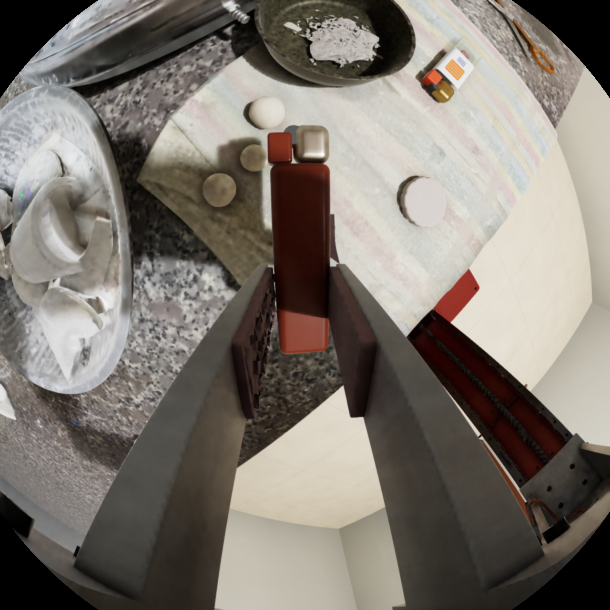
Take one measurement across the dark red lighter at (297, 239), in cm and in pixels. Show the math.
True span ≈ 1.9 cm
Opposite edges: (272, 240), (330, 238)
Span in the image = √((330 - 272)² + (240 - 238)²) = 58 px
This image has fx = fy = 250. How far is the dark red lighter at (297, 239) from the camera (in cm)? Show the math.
Distance from the camera = focal length × true span / span in the image = 250 × 1.9 / 58 = 8.2 cm
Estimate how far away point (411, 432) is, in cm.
2.6
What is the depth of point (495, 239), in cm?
101.2
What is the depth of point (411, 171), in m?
0.125
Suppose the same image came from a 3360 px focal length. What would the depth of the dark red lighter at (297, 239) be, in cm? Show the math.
Distance from the camera = focal length × true span / span in the image = 3360 × 1.9 / 58 = 110.1 cm
